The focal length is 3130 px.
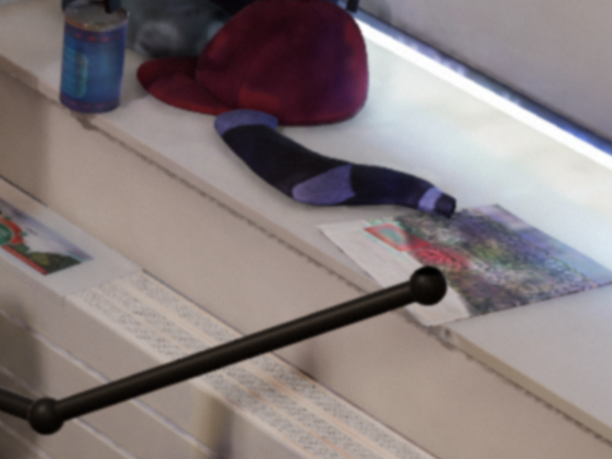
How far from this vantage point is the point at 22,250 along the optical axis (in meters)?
3.71

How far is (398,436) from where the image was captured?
3.42 metres

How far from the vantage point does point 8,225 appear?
3.76 meters

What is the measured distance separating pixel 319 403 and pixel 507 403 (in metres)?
0.27

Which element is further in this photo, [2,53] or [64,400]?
[2,53]

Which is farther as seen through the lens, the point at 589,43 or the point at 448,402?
the point at 589,43

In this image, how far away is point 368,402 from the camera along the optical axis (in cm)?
345.6

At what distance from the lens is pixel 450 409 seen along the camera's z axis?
11.013ft

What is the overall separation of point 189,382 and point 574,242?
0.46m

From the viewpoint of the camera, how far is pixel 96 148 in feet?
12.18

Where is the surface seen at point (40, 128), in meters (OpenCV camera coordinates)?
(-0.322, -0.122, 3.788)

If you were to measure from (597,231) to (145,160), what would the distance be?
1.762 feet

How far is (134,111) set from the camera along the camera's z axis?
3677 mm

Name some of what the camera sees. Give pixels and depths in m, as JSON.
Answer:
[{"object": "dark red cap", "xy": [313, 81], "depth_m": 3.673}, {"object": "dark curved cloth", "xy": [342, 189], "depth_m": 3.515}, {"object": "printed picture paper", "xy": [538, 268], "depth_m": 3.424}, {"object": "blue cylindrical container", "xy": [91, 64], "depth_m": 3.630}]

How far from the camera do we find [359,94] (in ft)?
12.21

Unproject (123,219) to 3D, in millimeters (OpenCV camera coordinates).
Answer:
(-216, -12, 3708)

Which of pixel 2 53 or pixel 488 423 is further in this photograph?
pixel 2 53

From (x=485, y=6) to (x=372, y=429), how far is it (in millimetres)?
586
